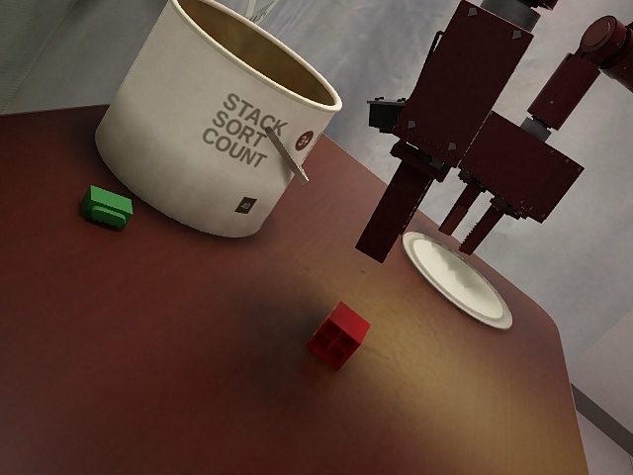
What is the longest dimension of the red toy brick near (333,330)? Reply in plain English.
From one end to the other, the red toy brick near (333,330) is roughly 1.9 inches.
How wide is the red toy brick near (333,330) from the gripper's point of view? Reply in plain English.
The real width of the red toy brick near (333,330) is roughly 1.3 inches.
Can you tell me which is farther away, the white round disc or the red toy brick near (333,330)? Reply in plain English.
Comparing the white round disc with the red toy brick near (333,330), the object at greater depth is the white round disc.
